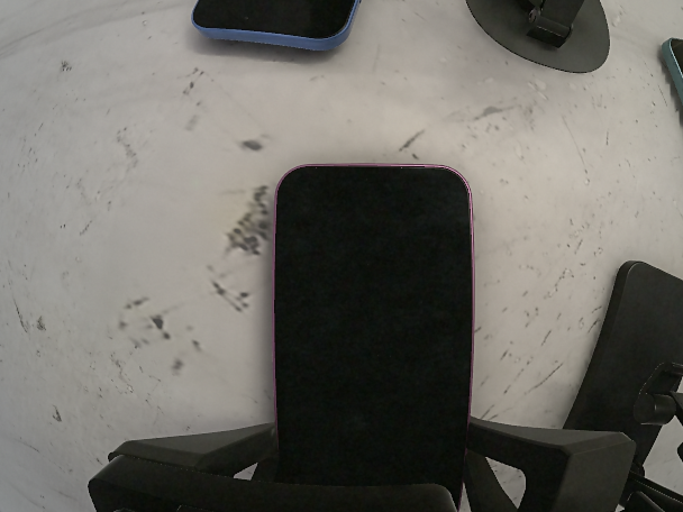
camera depth of the spot at x=470, y=435 (centimetres):
11.1
viewer distance to the black phone at x=404, y=247 (centimetres):
12.0
the spot at x=325, y=215 camera distance (centimetres):
12.3
viewer distance to the spot at x=255, y=353 (centimetres):
13.8
the spot at x=480, y=497 z distance from camera (centimetres):
9.6
